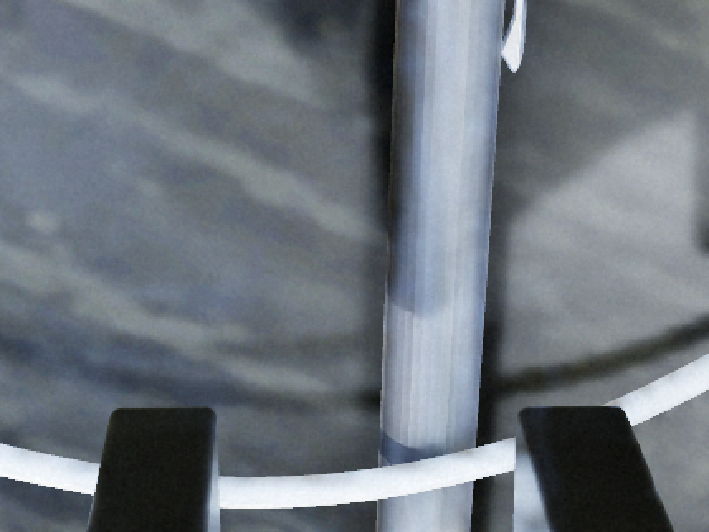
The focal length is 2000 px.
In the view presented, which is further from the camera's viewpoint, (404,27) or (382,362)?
(382,362)

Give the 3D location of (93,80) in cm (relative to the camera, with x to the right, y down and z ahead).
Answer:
(-2.2, -1.6, 17.0)

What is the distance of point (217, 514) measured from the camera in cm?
13.3

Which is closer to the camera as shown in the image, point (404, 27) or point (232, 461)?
point (404, 27)

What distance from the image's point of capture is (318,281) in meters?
0.18

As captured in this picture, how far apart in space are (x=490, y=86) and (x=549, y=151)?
0.046 feet

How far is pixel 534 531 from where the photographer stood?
0.410 ft

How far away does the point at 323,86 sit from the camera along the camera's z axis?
171mm

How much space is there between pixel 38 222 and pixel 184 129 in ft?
0.05

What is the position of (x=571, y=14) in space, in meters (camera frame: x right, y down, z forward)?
(0.018, -0.021, 0.168)

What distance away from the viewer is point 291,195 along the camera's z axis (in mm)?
176

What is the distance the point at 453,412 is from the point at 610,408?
4.5cm

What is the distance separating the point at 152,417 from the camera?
13.2 cm

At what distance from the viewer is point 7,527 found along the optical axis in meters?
0.19

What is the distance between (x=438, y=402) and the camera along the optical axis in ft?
0.58
